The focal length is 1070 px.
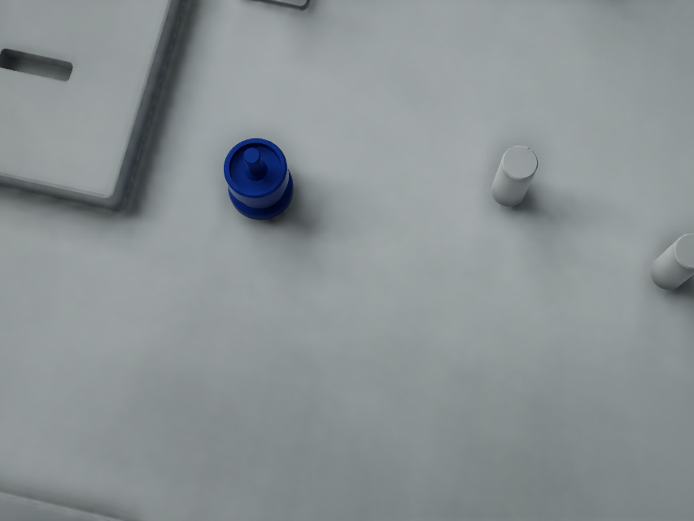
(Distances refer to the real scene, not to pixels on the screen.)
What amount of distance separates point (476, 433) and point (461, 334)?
2.1 centimetres

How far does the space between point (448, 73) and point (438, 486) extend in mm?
94

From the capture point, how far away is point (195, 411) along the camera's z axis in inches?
8.97

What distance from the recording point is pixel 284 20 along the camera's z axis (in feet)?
0.821

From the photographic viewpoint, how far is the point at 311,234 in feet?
0.778

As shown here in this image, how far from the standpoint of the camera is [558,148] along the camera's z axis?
0.792ft

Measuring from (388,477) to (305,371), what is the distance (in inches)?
1.12

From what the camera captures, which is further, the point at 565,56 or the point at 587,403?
the point at 565,56

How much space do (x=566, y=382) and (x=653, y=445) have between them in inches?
0.88

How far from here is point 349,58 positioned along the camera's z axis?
248mm

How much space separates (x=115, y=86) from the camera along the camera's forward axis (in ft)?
0.781

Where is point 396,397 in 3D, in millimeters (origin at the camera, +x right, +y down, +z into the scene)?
(11, 29, 228)

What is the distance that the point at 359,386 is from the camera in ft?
0.750

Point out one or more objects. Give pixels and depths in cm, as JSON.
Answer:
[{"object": "small blue grooved cylinder", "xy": [254, 194], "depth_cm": 22.4}]

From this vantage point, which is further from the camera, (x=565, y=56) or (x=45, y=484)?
(x=565, y=56)

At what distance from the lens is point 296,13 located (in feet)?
0.823

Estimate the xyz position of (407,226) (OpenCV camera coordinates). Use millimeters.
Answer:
(13, -8, 237)
